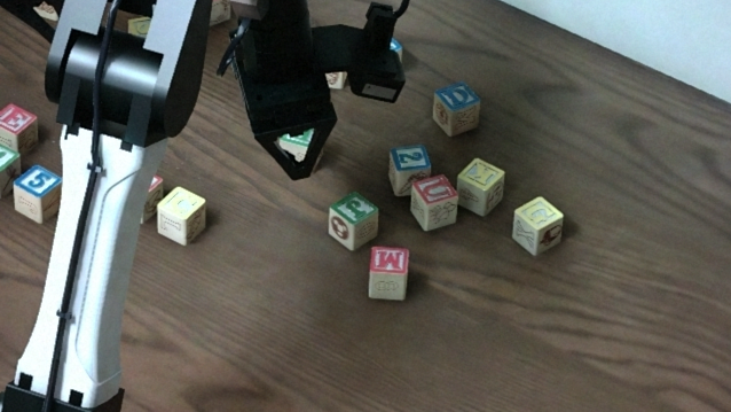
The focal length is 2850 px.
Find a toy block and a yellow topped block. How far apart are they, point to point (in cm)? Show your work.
Toy block: at (409, 168), depth ≈ 240.8 cm
Yellow topped block: at (534, 223), depth ≈ 236.4 cm
Offset across the image ≈ 11.4 cm
Depth offset = 240.8 − 236.4 = 4.4 cm
Distance = √(offset across the image² + depth offset²) = √(11.4² + 4.4²) = 12.2 cm
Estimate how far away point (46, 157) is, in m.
2.44
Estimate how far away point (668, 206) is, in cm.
243.5
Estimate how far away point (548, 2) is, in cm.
260.2
